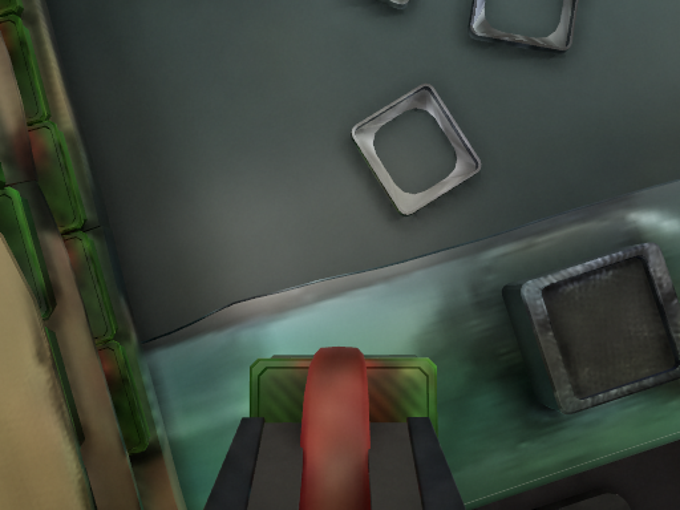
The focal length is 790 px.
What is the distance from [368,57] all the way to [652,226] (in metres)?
0.143

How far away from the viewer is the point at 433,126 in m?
0.344

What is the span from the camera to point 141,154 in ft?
1.114

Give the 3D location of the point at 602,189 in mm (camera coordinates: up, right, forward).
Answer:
(29, 114, 344)

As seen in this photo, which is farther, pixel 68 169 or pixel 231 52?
pixel 231 52

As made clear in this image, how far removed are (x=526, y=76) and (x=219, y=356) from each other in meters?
0.180

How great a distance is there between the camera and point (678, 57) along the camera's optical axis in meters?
0.349

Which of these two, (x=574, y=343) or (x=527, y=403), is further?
(x=527, y=403)

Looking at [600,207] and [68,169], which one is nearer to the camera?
[68,169]

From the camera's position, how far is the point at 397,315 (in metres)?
0.335

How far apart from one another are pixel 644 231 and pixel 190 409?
0.208 metres

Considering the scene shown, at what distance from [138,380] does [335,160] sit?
12.3 centimetres

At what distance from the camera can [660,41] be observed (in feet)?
1.145

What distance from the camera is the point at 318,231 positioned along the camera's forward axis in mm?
340

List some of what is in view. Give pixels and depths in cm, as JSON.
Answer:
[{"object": "grey square block", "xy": [622, 292], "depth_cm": 31.1}]

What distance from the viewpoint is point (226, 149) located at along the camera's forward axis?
1.118 ft

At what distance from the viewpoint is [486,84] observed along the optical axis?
346mm

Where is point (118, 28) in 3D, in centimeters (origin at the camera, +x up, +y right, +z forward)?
(9.8, -9.6, 34.3)
